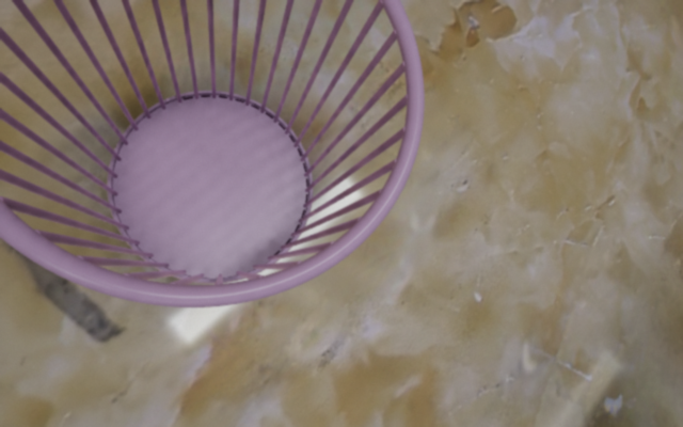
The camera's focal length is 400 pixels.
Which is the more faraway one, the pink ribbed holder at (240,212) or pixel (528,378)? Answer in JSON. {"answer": "pixel (528,378)"}
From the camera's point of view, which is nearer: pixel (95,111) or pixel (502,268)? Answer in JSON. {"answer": "pixel (95,111)"}
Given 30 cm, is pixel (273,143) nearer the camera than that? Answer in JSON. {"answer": true}
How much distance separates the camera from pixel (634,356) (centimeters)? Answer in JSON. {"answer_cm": 20.9}
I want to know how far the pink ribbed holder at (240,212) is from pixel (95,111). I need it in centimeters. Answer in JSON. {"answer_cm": 6.6}
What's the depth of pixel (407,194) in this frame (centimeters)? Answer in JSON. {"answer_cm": 18.4}
